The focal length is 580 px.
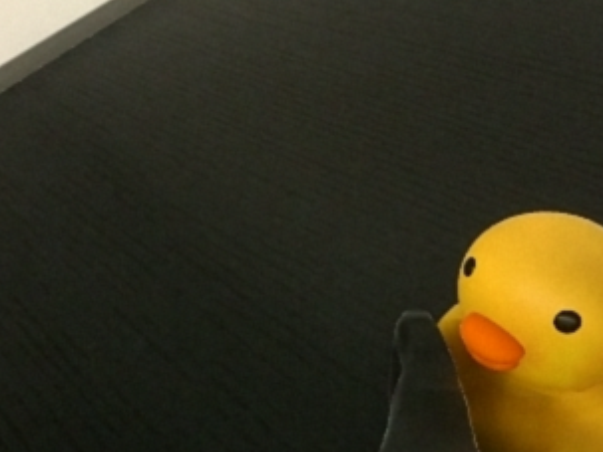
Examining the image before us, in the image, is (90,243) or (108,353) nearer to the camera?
(108,353)

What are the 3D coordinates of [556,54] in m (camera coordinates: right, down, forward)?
(0.104, -0.070, 0.229)

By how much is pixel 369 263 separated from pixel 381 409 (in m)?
0.04

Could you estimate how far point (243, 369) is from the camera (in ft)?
0.54

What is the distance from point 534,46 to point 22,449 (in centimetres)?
23.0

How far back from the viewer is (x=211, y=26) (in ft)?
0.97

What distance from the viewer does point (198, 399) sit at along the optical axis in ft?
0.53

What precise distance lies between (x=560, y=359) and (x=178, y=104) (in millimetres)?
205

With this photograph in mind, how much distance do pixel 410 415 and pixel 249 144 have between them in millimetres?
166

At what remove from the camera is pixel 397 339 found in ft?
0.32

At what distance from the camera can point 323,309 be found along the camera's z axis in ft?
0.56

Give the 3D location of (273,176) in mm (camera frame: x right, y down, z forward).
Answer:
(-10, -19, 213)

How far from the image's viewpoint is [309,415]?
6.03 inches

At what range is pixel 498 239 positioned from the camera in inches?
3.71

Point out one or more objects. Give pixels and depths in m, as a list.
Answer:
- yellow rubber duck (542, 375): 0.090 m

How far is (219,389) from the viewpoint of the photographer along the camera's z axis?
0.16 metres

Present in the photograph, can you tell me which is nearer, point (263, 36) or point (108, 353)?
point (108, 353)
